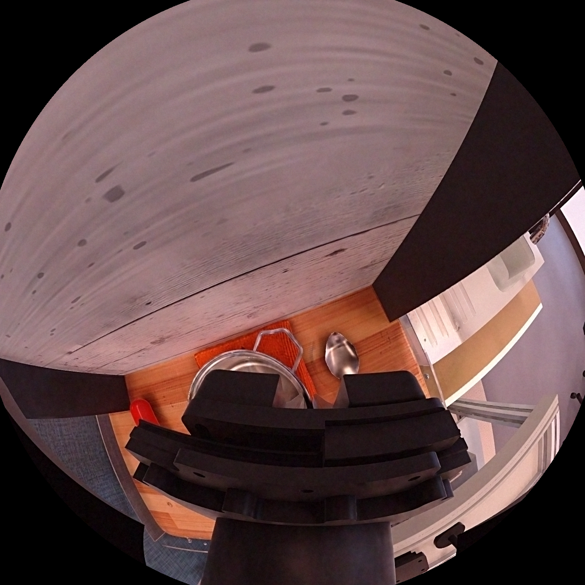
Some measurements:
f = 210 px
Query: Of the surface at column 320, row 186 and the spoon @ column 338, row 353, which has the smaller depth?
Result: surface at column 320, row 186
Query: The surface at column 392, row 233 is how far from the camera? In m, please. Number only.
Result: 0.115
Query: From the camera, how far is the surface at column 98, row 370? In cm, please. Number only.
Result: 14.8
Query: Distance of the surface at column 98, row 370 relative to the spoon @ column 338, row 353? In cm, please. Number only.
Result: 25.4
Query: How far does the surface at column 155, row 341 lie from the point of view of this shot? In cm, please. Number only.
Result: 13.4
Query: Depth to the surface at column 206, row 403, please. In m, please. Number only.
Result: 0.039
